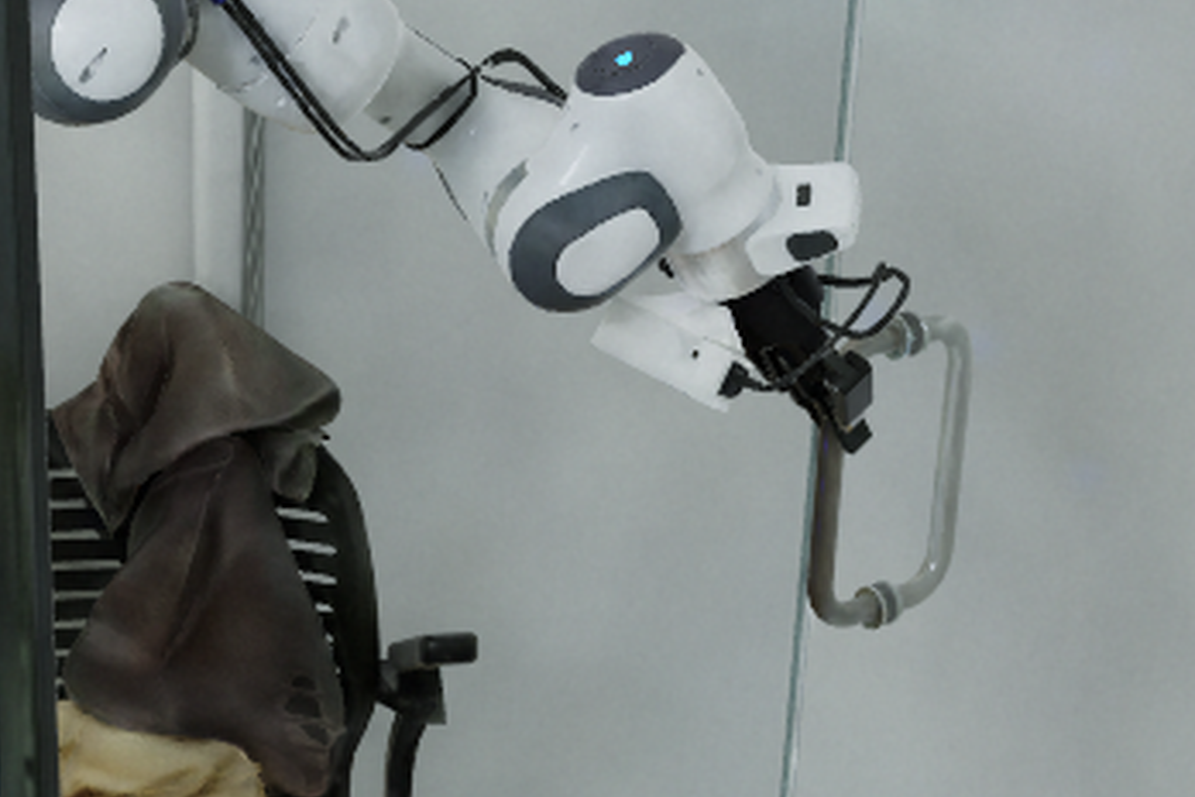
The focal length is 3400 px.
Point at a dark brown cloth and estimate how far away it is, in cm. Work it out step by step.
Location: (238, 606)
Edges: (196, 285), (201, 738)
Apparent size = √((201 - 196)² + (738 - 285)²) = 453 px
Physical size ≈ 38.1 cm
Depth = focal length × physical size / apparent size = 3400 × 38.1 / 453 = 286.0 cm
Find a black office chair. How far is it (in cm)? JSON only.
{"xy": [420, 705], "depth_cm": 287.8}
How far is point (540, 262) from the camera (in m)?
2.142
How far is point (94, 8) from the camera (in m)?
1.872
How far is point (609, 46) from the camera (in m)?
2.141
